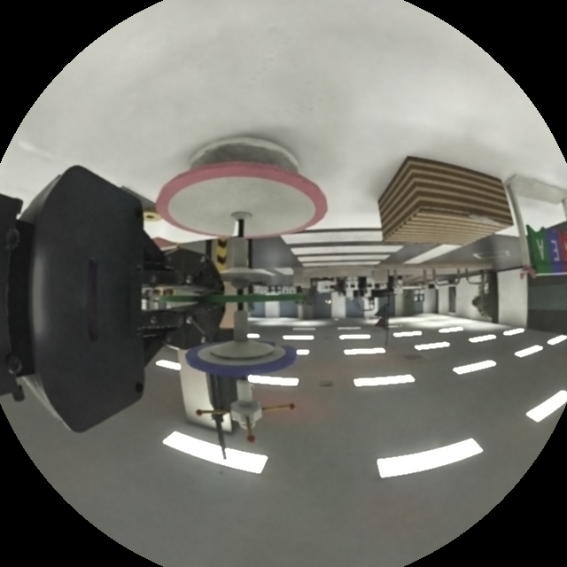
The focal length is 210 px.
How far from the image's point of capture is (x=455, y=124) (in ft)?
0.41

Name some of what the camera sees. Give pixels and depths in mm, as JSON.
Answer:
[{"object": "round plate", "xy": [223, 368], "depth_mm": 187}, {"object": "big platter", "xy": [292, 203], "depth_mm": 231}, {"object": "striped box", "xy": [411, 213], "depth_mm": 227}]

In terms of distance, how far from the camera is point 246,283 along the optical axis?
250 millimetres

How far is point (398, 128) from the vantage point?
16.2cm

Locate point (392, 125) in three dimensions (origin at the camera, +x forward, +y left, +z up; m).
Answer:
(0.159, -0.115, 0.167)

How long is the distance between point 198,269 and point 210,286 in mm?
23

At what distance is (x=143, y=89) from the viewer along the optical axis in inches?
3.82

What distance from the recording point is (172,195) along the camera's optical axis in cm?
18.8

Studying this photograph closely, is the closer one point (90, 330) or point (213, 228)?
point (90, 330)

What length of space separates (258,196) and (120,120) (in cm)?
17.9

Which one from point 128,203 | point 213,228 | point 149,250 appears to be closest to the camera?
point 128,203

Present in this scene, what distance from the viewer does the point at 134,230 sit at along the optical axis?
66 millimetres

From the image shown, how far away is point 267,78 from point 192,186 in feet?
0.40

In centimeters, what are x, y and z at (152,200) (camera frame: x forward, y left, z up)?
(31.5, 23.8, 15.1)

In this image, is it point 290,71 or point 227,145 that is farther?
point 227,145

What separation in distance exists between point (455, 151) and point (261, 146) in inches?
9.65

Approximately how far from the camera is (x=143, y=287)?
0.307 feet

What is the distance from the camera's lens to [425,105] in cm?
11.8
